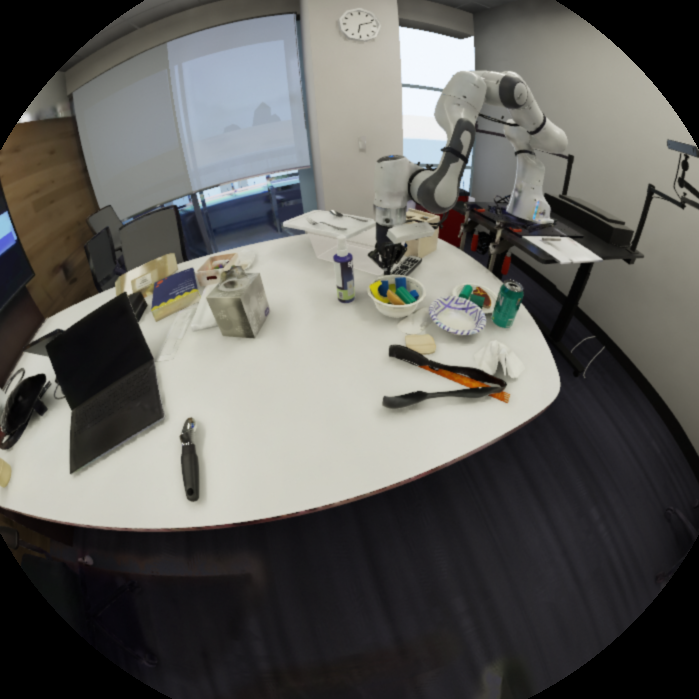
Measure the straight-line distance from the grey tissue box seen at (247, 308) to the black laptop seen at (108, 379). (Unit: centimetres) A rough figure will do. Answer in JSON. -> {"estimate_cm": 48}
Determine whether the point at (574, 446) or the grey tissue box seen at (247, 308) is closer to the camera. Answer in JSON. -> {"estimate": "grey tissue box seen at (247, 308)"}
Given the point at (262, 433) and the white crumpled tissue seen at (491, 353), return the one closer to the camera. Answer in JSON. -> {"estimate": "point at (262, 433)"}
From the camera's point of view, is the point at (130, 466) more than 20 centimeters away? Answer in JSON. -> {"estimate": true}
